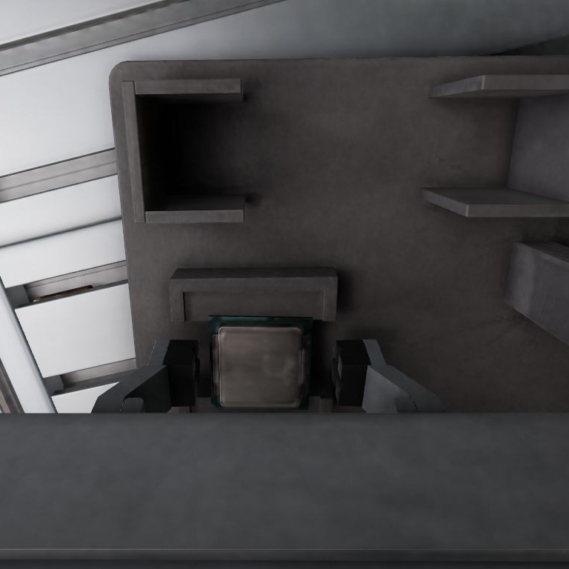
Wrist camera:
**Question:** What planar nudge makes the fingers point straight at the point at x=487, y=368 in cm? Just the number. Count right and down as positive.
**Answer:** [8.8, 1.4]

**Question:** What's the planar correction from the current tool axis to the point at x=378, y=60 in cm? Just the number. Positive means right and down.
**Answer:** [3.6, -9.6]

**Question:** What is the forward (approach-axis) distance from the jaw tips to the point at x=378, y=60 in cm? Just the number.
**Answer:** 2.8

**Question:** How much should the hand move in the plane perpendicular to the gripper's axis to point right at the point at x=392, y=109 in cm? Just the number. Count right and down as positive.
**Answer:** [4.2, -8.1]

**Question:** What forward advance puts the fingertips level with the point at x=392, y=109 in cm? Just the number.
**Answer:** 2.5

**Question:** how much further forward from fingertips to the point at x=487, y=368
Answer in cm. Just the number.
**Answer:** 0.8

